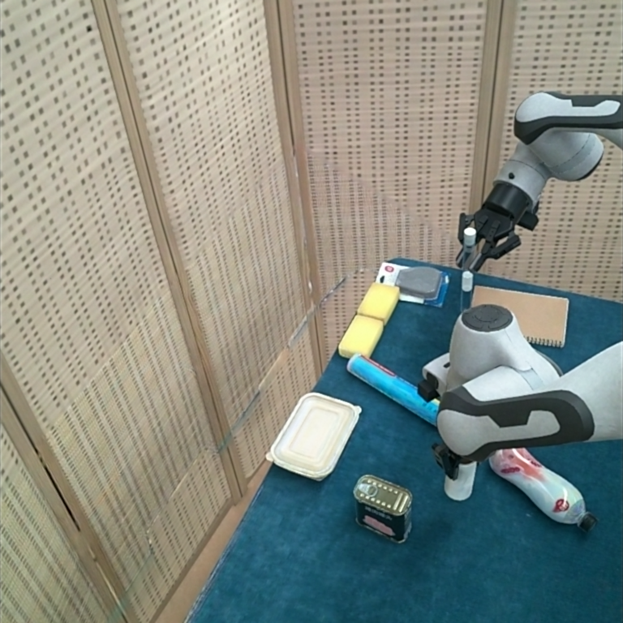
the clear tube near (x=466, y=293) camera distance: 4.8 feet
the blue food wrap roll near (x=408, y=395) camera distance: 4.9 feet
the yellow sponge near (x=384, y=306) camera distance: 5.6 feet
